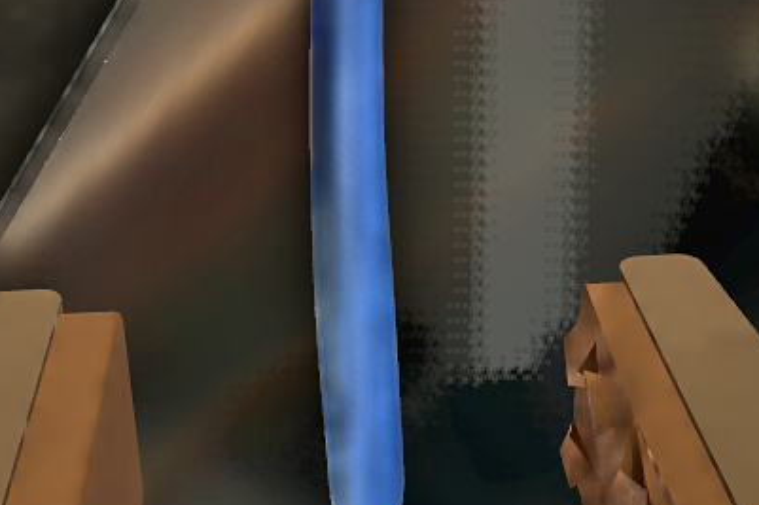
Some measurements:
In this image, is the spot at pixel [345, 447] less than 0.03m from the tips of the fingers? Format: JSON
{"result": false}
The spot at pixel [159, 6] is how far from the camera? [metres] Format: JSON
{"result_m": 0.114}
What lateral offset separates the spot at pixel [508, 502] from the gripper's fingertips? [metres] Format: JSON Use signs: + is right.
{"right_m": 0.020}
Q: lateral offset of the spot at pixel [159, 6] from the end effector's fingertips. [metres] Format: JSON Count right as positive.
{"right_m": -0.014}
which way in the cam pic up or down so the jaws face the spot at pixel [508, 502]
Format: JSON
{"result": "down"}
